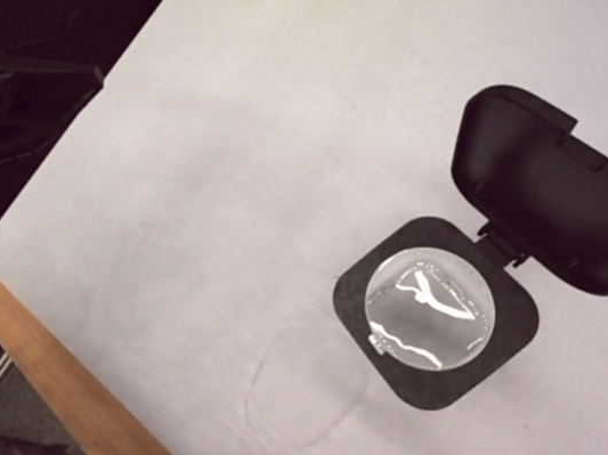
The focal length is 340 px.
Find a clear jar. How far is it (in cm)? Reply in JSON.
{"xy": [432, 313], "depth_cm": 22.4}
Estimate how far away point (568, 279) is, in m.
0.14
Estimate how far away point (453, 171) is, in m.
0.15
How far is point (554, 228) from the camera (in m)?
0.13
